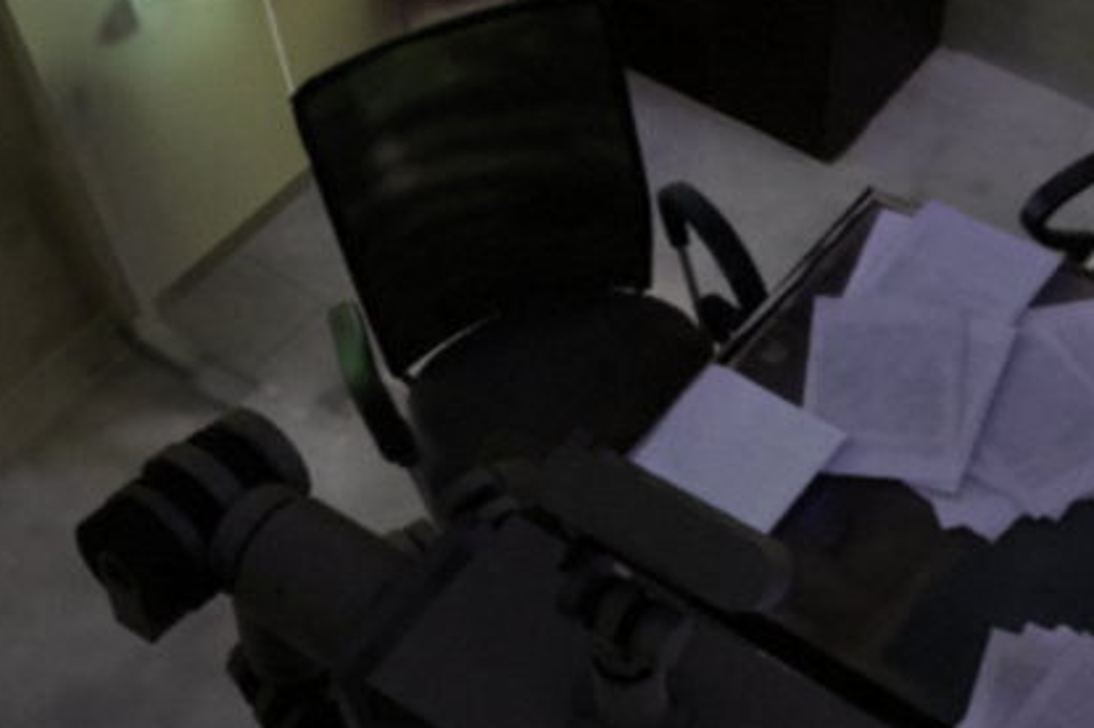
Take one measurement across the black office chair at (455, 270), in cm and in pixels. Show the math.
Actual span ~ 52.8 cm
Edges: (332, 332), (645, 176)
Span in the image = sqrt((645 - 332)**2 + (332 - 176)**2) = 350 px
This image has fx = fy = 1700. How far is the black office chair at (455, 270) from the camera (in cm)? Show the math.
Distance = focal length * actual span / span in the image = 1700 * 52.8 / 350 = 256.5 cm
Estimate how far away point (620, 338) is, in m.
2.649
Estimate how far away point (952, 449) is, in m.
2.199
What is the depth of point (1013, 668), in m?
2.017
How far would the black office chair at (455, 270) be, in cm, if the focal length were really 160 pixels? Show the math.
Distance = focal length * actual span / span in the image = 160 * 52.8 / 350 = 24.1 cm
